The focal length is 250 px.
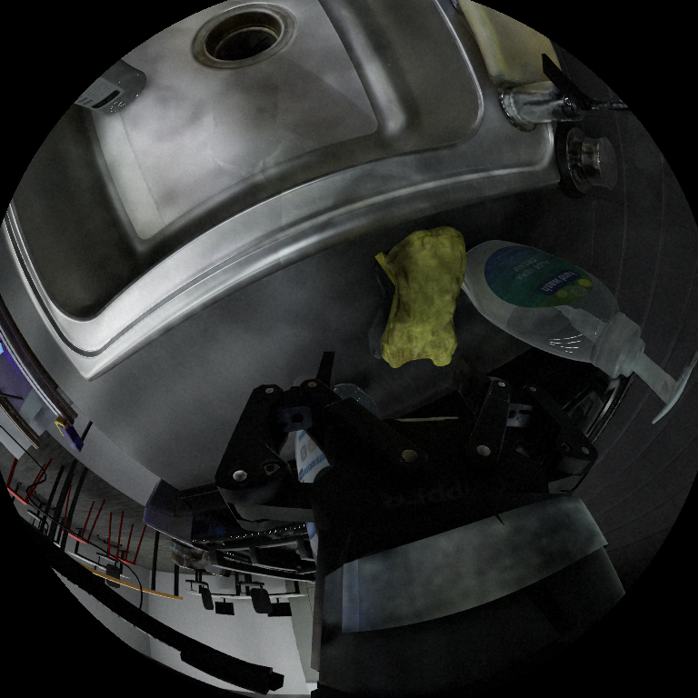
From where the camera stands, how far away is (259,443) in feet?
0.25

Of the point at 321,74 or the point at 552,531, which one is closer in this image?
the point at 552,531

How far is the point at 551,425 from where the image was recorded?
3.32 inches

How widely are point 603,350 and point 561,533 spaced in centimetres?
10.4

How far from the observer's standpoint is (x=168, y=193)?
18.7 cm

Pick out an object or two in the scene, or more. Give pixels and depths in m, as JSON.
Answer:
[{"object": "clear soap dispenser", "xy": [528, 286], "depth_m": 0.114}, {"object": "yellow sponge", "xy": [424, 295], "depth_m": 0.161}]

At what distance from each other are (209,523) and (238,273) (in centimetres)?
27.0

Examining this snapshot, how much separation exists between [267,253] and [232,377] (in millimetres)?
102

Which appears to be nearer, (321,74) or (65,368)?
(65,368)

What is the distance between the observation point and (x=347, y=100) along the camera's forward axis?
0.18m

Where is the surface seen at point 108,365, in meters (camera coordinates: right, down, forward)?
(-0.197, 0.014, 0.142)

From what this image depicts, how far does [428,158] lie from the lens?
0.12m

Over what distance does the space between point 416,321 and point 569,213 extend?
0.707ft

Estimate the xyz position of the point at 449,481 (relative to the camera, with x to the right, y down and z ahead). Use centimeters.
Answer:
(3.0, 4.0, 6.5)

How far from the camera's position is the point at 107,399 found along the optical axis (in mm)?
163

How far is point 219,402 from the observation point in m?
0.19

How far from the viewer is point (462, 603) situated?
0.02 meters
